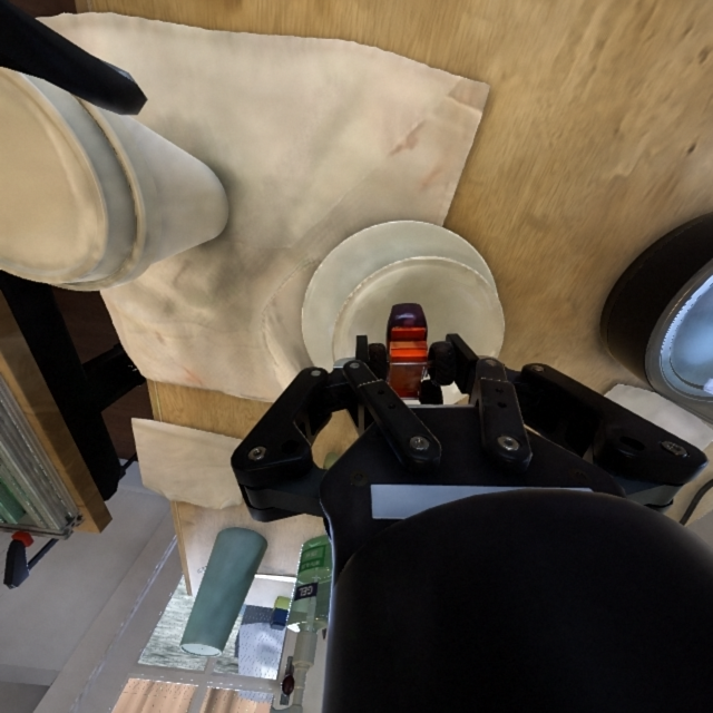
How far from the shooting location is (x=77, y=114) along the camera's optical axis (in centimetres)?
9.0

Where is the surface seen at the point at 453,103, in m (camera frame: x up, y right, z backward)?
(0.167, 0.064, -0.167)

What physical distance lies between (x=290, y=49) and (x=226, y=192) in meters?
0.096

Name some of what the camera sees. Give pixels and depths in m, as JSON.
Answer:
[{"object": "white napkin", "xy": [207, 460], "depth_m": 0.345}]

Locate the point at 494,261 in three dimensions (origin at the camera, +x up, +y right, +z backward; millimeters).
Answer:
(81, 117, -217)

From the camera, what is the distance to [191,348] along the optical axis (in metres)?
0.263

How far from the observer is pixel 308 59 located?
16.2cm

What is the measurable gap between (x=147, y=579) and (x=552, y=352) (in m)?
1.940

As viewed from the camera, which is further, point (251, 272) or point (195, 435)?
point (195, 435)

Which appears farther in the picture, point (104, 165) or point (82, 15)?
point (82, 15)

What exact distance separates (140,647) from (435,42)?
6.508 feet

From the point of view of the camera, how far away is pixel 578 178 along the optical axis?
188 mm

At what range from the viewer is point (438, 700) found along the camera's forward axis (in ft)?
0.086

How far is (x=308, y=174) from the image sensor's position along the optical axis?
0.188 metres

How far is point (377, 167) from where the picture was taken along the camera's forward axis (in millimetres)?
187

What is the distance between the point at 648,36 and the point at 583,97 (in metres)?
0.039

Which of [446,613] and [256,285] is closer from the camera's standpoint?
[446,613]

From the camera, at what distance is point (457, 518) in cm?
3.9
